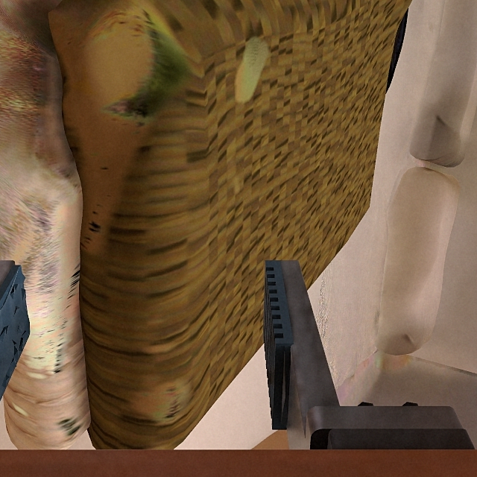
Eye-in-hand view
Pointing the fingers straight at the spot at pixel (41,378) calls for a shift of six centimetres to the left and ten centimetres down.
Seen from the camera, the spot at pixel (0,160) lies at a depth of thirty centimetres.
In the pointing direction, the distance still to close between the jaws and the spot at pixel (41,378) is ten centimetres.
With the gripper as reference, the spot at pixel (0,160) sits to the left.
